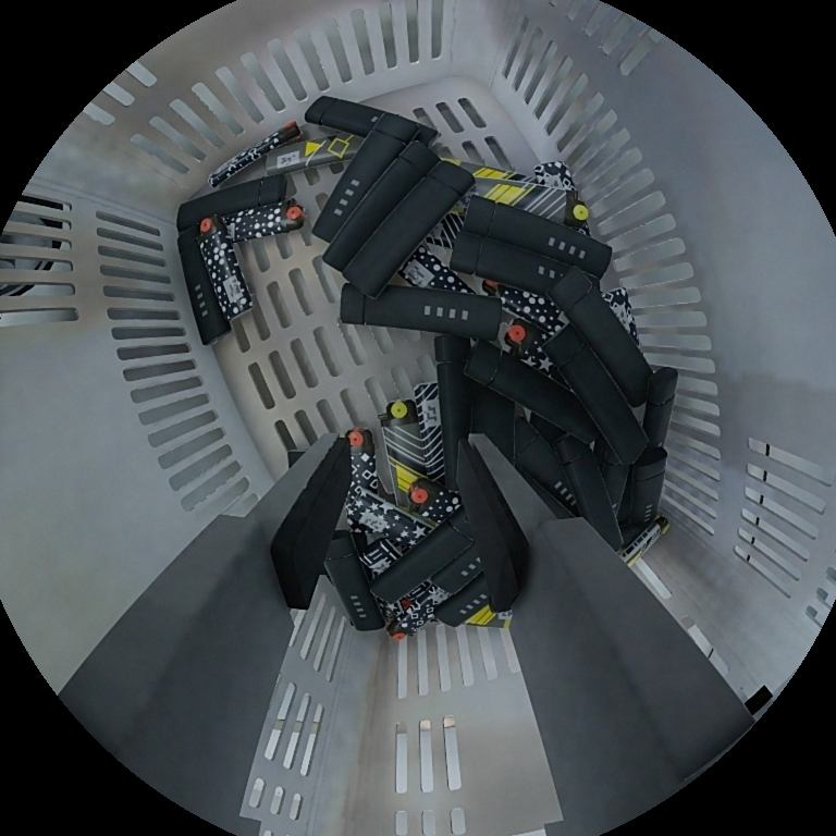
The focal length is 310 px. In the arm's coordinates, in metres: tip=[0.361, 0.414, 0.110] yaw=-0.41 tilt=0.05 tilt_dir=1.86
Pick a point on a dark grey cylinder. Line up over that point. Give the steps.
Dark grey cylinder: pixel (482, 256)
Spot straight below the gripper: (412, 395)
Gap right in the picture ~ 0.034 m
Gap up in the picture ~ 0.073 m
Picture right, in the arm's axes = (cos(yaw), sin(yaw)) = (cos(-0.41), sin(-0.41)) = (0.917, -0.399)
Picture up, in the arm's axes = (-sin(yaw), cos(yaw)) = (0.399, 0.917)
Move = gap right * picture right + gap up * picture up = 0.034 * (0.917, -0.399) + 0.073 * (0.399, 0.917) = (0.060, 0.053) m
Goal = tip + move = (0.361, 0.414) + (0.060, 0.053) = (0.421, 0.467) m
Distance to move = sqrt(0.060**2 + 0.053**2) = 0.080 m
Lined up already (within 0.02 m)? 0.080 >= 0.02, so no
